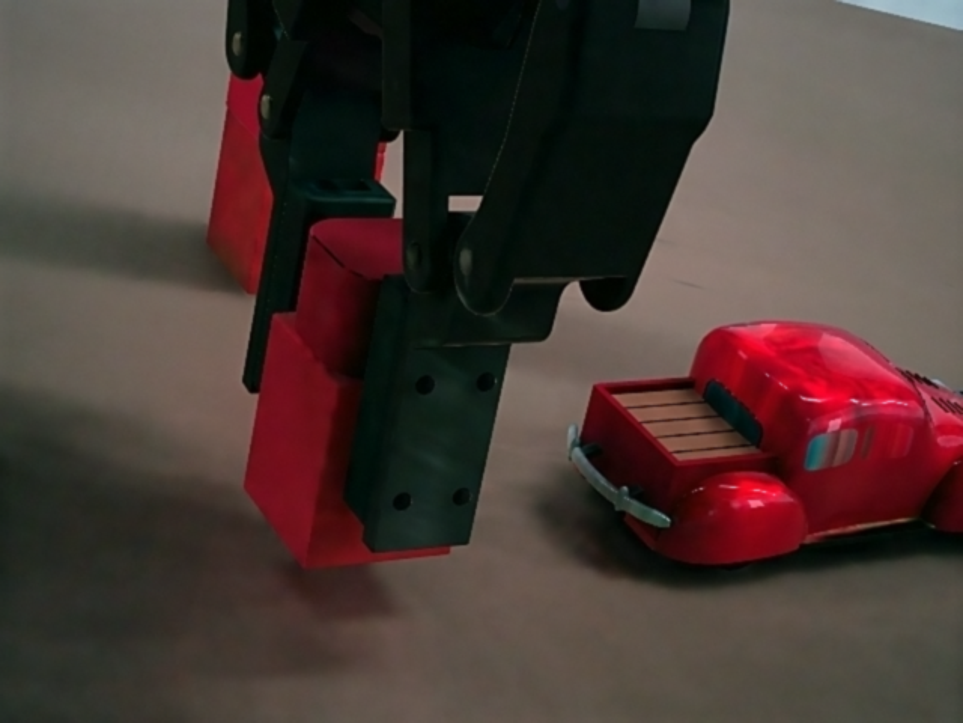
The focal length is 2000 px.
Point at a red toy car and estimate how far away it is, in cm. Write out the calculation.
Position in the image: (786, 419)
Endpoints: (751, 321), (782, 552)
Span in the image = sqrt((782 - 751)^2 + (552 - 321)^2) = 233 px
True span ≈ 5.3 cm
Distance from the camera = focal length * true span / span in the image = 2000 * 5.3 / 233 = 45.5 cm
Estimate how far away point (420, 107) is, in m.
0.323
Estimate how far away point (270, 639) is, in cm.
37.9
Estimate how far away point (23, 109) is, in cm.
58.9
